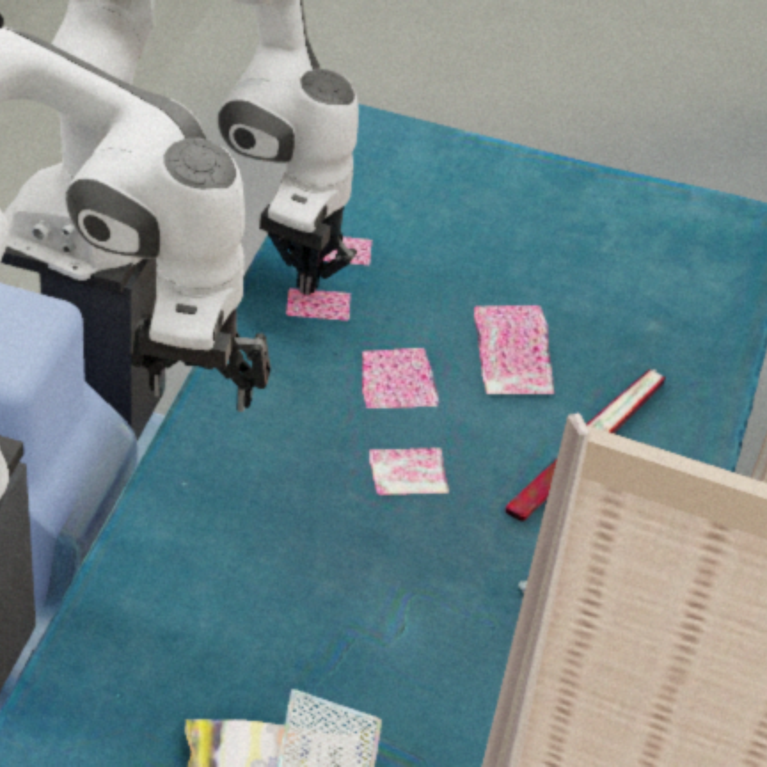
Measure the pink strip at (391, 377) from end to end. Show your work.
Real size ≈ 9.5 cm
Endpoints: (362, 379), (433, 376)
Size in the image = √((433 - 362)² + (379 - 376)²) = 71 px
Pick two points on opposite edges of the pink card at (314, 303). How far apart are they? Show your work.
Real size ≈ 8.5 cm
Endpoints: (287, 301), (349, 306)
Size in the image = √((349 - 287)² + (306 - 301)²) = 62 px
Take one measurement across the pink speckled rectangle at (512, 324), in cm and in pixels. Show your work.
Real size ≈ 9.8 cm
Endpoints: (476, 326), (546, 323)
Size in the image = √((546 - 476)² + (326 - 323)²) = 70 px
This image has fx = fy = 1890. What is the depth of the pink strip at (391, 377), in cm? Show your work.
Distance from the camera = focal length · real size / size in the image = 1890 · 9.5 / 71 = 252.9 cm
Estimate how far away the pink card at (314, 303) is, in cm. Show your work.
Distance from the camera = focal length · real size / size in the image = 1890 · 8.5 / 62 = 259.1 cm
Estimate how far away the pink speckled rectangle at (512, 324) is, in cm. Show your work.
Distance from the camera = focal length · real size / size in the image = 1890 · 9.8 / 70 = 264.6 cm
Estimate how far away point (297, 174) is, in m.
2.450
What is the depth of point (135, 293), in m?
2.679
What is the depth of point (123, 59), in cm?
240.1
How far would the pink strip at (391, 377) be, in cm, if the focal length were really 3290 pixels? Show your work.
Distance from the camera = focal length · real size / size in the image = 3290 · 9.5 / 71 = 440.2 cm
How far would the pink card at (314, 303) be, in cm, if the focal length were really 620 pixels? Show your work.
Distance from the camera = focal length · real size / size in the image = 620 · 8.5 / 62 = 85.0 cm
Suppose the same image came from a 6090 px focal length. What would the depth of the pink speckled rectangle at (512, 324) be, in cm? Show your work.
Distance from the camera = focal length · real size / size in the image = 6090 · 9.8 / 70 = 852.6 cm
